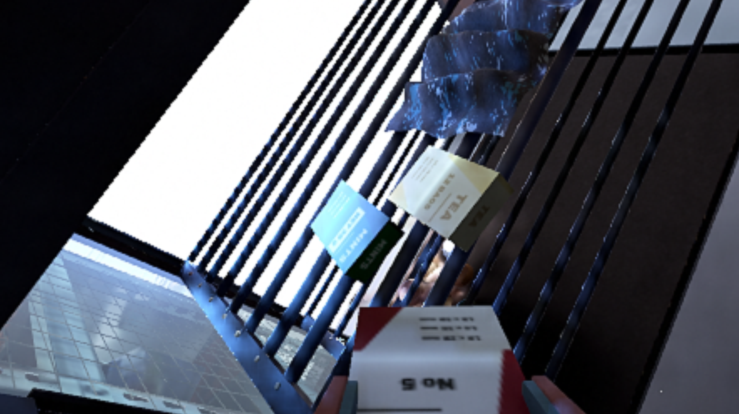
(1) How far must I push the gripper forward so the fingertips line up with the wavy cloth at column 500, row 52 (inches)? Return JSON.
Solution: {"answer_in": 9.0}
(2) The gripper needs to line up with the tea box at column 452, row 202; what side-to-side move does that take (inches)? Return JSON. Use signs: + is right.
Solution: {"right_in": 1.1}
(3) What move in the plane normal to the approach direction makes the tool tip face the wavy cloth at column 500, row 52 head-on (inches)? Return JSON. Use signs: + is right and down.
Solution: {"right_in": 3.0, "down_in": -7.4}
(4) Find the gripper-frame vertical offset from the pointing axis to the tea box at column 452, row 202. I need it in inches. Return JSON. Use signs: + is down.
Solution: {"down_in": -2.4}
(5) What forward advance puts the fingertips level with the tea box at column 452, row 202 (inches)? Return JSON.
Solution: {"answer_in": 6.7}
